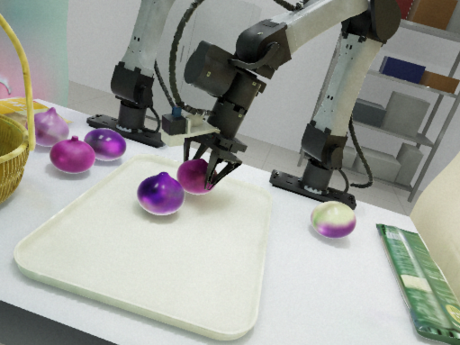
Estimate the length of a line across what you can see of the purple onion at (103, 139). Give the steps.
Real span ≈ 7.1 cm
Opposite edges: (96, 128), (116, 158)
Span in the image = sqrt((116 - 96)^2 + (158 - 128)^2) = 36 px
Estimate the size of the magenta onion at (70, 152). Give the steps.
Real span ≈ 6.5 cm
Opposite edges: (64, 139), (80, 172)
Span in the image = sqrt((80 - 64)^2 + (172 - 139)^2) = 37 px
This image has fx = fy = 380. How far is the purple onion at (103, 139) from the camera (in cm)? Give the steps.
Depth = focal length * real span / span in the image = 380 * 7.1 / 36 = 74.9 cm
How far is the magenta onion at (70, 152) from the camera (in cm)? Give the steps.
Depth = focal length * real span / span in the image = 380 * 6.5 / 37 = 66.8 cm
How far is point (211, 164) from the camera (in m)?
0.630
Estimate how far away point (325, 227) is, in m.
0.665
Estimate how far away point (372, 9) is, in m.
0.666
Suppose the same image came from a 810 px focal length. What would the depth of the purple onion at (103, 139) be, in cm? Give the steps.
Depth = focal length * real span / span in the image = 810 * 7.1 / 36 = 159.8 cm
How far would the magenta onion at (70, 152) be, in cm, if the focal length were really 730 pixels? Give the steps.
Depth = focal length * real span / span in the image = 730 * 6.5 / 37 = 128.2 cm
